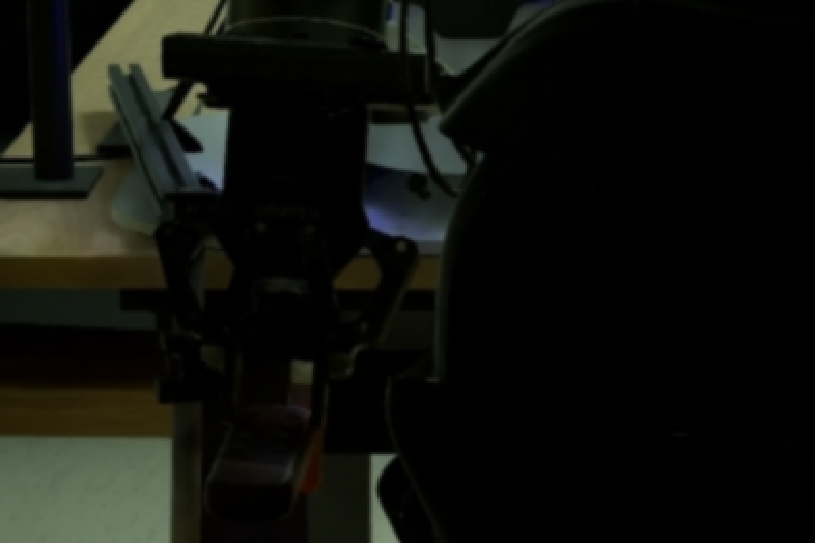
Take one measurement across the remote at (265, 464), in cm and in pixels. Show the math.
Physical span ≈ 4.5 cm
Opposite edges: (220, 450), (302, 477)
Apparent span = √((302 - 220)² + (477 - 450)²) = 86 px
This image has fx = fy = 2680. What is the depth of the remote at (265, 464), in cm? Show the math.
Depth = focal length · physical span / apparent span = 2680 · 4.5 / 86 = 140.2 cm
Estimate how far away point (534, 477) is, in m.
1.018
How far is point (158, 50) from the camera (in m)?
2.386
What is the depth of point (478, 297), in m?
1.003
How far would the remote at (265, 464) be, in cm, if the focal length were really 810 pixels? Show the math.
Depth = focal length · physical span / apparent span = 810 · 4.5 / 86 = 42.4 cm
